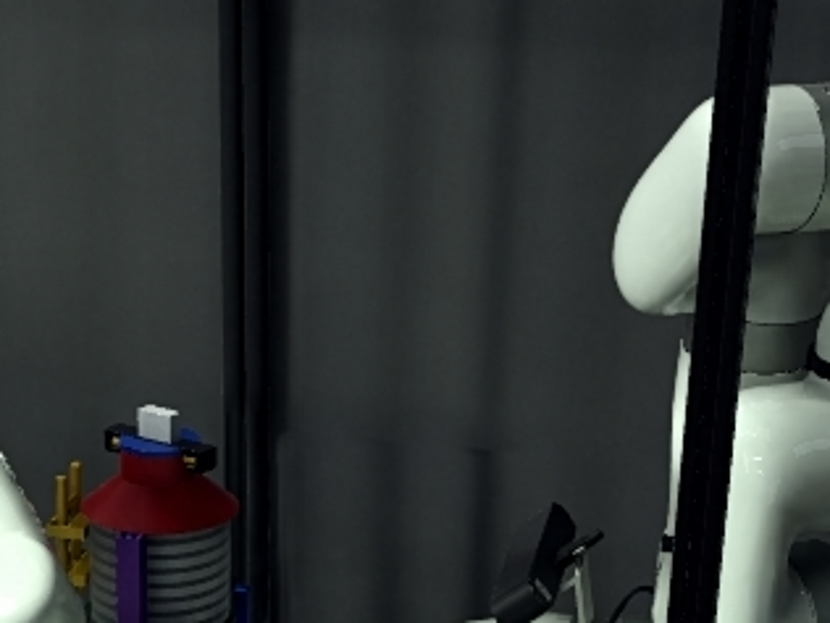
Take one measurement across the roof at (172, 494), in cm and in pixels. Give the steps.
Physical size ≈ 11.4 cm
Edges: (94, 489), (238, 500)
Apparent size = √((238 − 94)² + (500 − 489)²) = 144 px
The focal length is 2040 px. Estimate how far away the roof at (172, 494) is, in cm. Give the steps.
Depth = focal length × physical size ÷ apparent size = 2040 × 11.4 ÷ 144 = 161.5 cm
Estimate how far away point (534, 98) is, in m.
1.794
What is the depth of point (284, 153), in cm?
188.5
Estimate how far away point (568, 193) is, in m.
1.813
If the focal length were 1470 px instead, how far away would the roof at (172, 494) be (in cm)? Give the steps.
Depth = focal length × physical size ÷ apparent size = 1470 × 11.4 ÷ 144 = 116.4 cm
